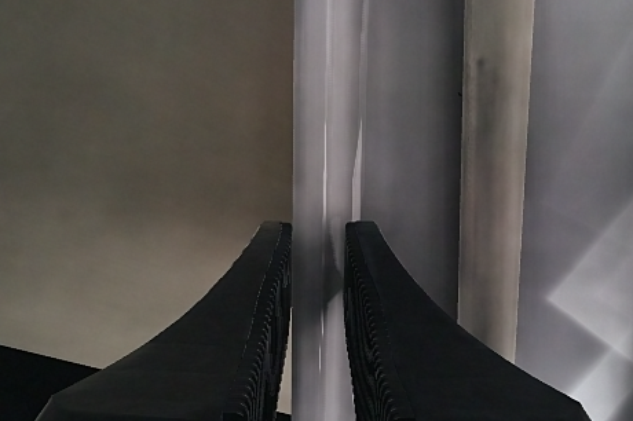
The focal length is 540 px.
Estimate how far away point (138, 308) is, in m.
0.256
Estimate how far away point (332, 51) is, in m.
0.111
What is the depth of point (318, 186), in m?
0.116
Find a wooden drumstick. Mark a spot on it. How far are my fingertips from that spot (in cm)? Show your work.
Where the fingertips would meet: at (317, 259), depth ≈ 12.6 cm
Wooden drumstick: at (498, 40), depth ≈ 11.3 cm
Forward = object depth - fingertip depth = 11.3 - 12.6 = -1.3 cm
Right of the fingertips ≈ 3.8 cm
Down from the fingertips ≈ -4.8 cm
Total distance = √(forward² + right² + down²) = √((-1.3)² + 3.8² + (-4.8)²) = 6.3 cm
